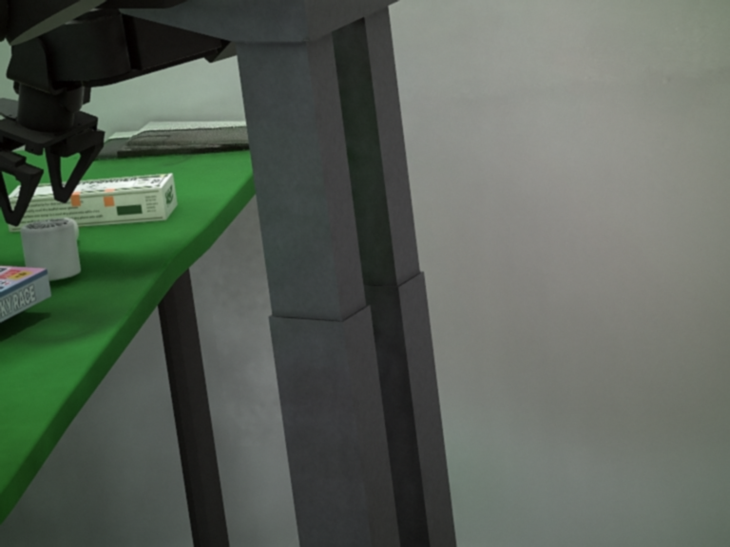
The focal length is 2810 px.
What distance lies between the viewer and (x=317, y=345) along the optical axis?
2.40 m

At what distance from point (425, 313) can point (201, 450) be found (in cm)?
83.6

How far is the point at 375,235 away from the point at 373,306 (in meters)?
0.07

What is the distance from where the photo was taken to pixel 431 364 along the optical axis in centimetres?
250.7

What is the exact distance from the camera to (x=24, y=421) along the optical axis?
247.8cm

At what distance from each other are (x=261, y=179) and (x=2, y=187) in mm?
532

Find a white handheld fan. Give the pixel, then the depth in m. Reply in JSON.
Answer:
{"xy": [45, 251], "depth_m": 2.860}

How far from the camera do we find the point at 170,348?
324.1cm

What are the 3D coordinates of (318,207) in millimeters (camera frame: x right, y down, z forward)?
(-39, -55, 2355)

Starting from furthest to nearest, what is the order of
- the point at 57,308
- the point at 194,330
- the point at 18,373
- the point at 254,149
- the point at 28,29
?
1. the point at 194,330
2. the point at 57,308
3. the point at 18,373
4. the point at 254,149
5. the point at 28,29

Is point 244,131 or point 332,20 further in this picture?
point 244,131

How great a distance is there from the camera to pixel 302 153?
2.35 m

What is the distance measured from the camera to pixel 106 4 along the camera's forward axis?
2.32 meters

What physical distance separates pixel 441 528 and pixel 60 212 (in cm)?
73.1

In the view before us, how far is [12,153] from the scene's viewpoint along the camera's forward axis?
9.220ft

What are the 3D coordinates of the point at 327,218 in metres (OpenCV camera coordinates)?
(-0.031, -0.046, 2.354)

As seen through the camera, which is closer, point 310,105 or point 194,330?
point 310,105

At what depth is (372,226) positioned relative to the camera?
2449mm
